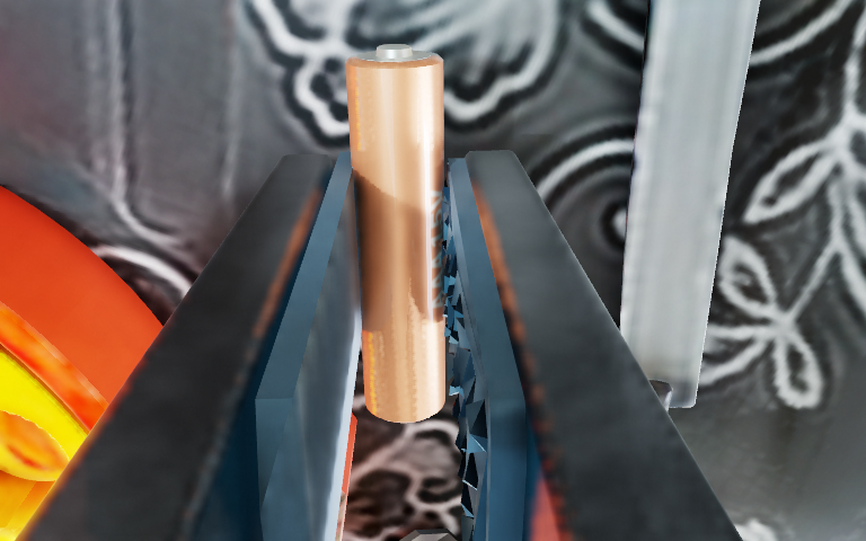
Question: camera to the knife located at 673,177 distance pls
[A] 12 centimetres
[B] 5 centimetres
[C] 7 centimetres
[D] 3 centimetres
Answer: [A]

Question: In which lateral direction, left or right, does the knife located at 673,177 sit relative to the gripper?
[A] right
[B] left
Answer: [A]

